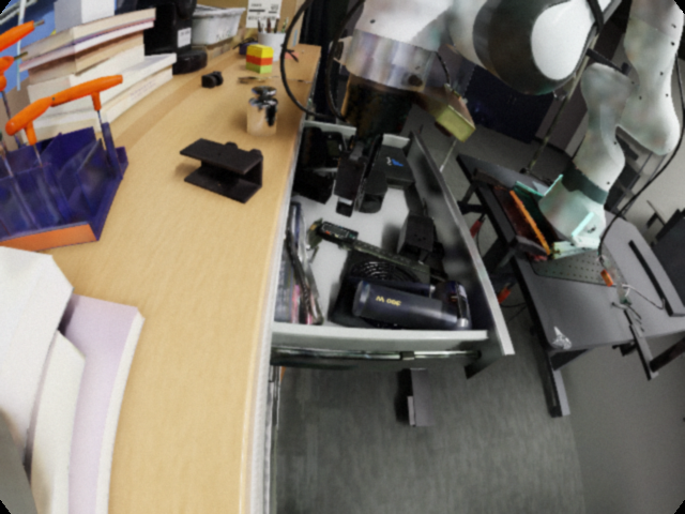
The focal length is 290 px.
The front-to-back separation from the black bracket at <231, 174> back to the point at <309, 18> is 73.9 centimetres.
As the crow flies, the digital caliper at <341, 233> to the book at <69, 373> is 38.8 centimetres.
The segment joining the orange strip at <516, 200> and the black bracket at <231, 174> has a length of 58.9 centimetres.
